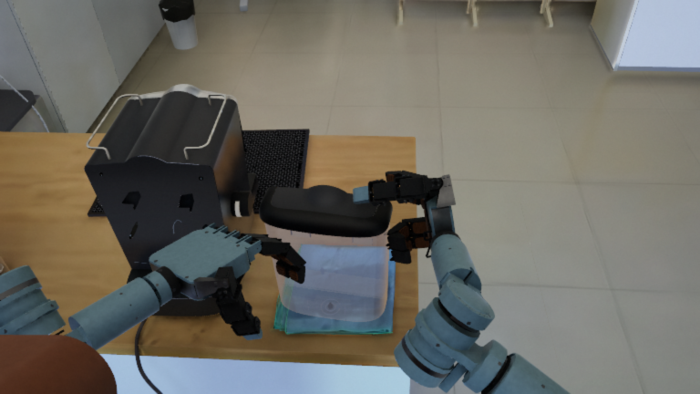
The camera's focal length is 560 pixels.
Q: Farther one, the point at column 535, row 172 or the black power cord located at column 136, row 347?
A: The point at column 535, row 172.
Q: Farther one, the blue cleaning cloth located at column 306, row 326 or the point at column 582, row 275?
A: The point at column 582, row 275.
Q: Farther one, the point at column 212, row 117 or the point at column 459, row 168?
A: The point at column 459, row 168.
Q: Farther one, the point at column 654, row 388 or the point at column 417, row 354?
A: The point at column 654, row 388.
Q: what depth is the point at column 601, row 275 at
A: 2.06 m.
